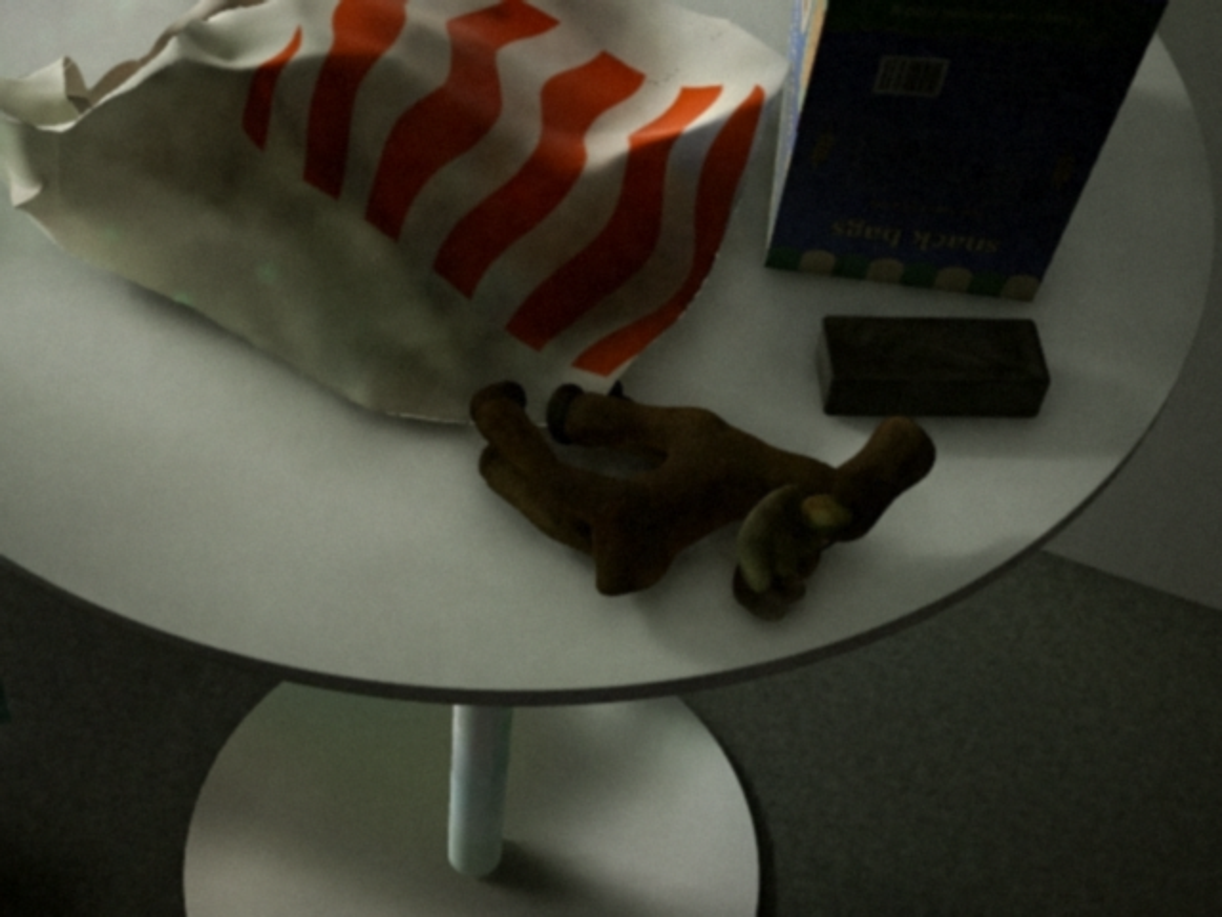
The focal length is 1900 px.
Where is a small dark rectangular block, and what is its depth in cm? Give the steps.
Position in the image: (1005, 375)
Endpoints: (815, 365), (1048, 368)
Size in the image = √((1048 - 815)² + (368 - 365)²) = 233 px
Actual size ≈ 12.9 cm
Distance = focal length × actual size / size in the image = 1900 × 12.9 / 233 = 105.2 cm
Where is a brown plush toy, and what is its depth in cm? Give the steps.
Position in the image: (625, 520)
Endpoints: (481, 474), (874, 524)
Size in the image = √((874 - 481)² + (524 - 474)²) = 396 px
Actual size ≈ 20.5 cm
Distance = focal length × actual size / size in the image = 1900 × 20.5 / 396 = 98.4 cm
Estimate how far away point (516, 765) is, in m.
2.11
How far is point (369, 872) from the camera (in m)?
2.01
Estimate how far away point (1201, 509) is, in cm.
223.1
